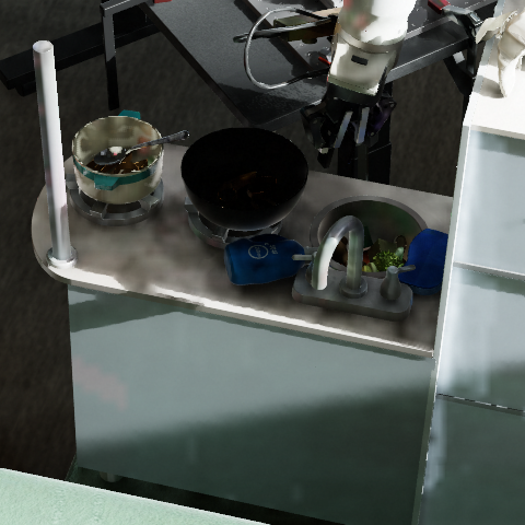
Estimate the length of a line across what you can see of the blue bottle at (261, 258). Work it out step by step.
Real size ≈ 10.6 cm
Edge pixels: (225, 266), (304, 250)
Apparent size = sqrt((304 - 225)^2 + (266 - 250)^2) = 81 px
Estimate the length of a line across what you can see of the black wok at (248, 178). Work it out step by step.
Real size ≈ 16.8 cm
Edge pixels: (182, 178), (307, 178)
Apparent size = 307 - 182 = 125 px
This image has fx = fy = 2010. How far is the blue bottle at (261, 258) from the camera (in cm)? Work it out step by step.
Distance = focal length * real size / apparent size = 2010 * 10.6 / 81 = 263.0 cm
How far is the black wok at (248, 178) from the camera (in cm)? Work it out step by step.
Distance = focal length * real size / apparent size = 2010 * 16.8 / 125 = 270.1 cm
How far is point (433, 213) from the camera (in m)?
2.773
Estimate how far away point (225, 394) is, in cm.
273.7
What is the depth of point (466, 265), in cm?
247.6
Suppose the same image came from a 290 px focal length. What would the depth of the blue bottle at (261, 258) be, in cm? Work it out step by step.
Distance = focal length * real size / apparent size = 290 * 10.6 / 81 = 38.0 cm
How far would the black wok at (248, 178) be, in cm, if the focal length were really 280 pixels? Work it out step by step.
Distance = focal length * real size / apparent size = 280 * 16.8 / 125 = 37.6 cm
